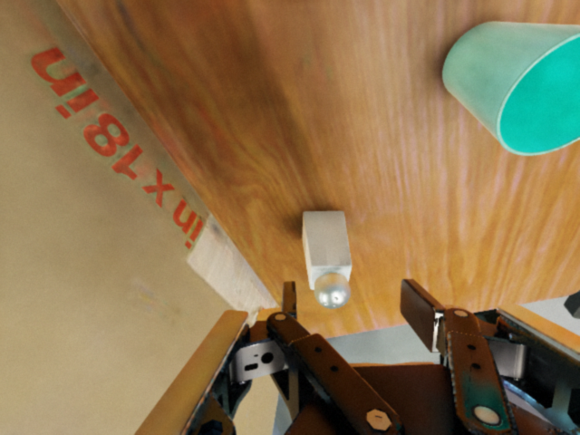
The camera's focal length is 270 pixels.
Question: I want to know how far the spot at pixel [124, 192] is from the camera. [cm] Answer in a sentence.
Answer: The depth of the spot at pixel [124, 192] is 19.1 cm.

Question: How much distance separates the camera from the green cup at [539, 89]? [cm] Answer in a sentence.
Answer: From where the picture was taken, the green cup at [539, 89] is about 14.0 cm away.

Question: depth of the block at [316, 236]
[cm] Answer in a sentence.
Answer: From the viewpoint of this photo, the block at [316, 236] is 21.1 cm away.

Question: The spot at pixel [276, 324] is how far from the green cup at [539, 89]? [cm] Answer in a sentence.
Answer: The vector from the green cup at [539, 89] to the spot at pixel [276, 324] has a length of 17.5 cm.

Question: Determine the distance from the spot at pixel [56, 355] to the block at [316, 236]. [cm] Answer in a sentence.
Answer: The real-world distance between the spot at pixel [56, 355] and the block at [316, 236] is approximately 16.8 cm.

